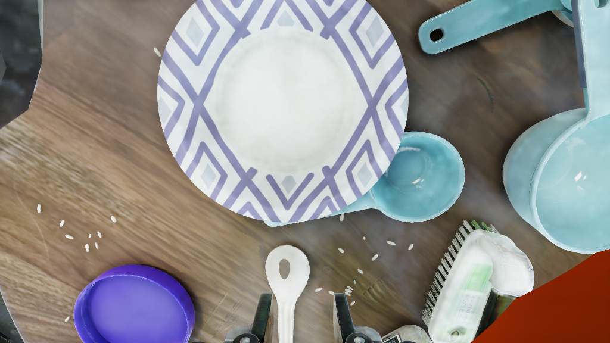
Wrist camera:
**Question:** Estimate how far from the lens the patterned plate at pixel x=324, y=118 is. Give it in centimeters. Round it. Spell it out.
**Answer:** Twenty-two centimetres

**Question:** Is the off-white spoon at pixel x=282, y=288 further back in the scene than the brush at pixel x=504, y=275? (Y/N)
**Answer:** Y

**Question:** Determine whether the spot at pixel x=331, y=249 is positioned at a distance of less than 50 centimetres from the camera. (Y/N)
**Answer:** Y

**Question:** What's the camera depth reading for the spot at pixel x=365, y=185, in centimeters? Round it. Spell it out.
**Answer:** Twenty centimetres

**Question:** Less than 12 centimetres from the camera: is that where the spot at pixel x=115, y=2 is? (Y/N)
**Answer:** N

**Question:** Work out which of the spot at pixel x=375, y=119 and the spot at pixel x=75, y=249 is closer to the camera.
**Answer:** The spot at pixel x=375, y=119

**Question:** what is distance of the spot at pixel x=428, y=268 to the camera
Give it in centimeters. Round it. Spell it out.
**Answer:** Twenty-six centimetres

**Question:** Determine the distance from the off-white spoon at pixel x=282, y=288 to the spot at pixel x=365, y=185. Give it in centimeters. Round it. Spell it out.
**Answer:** Twelve centimetres

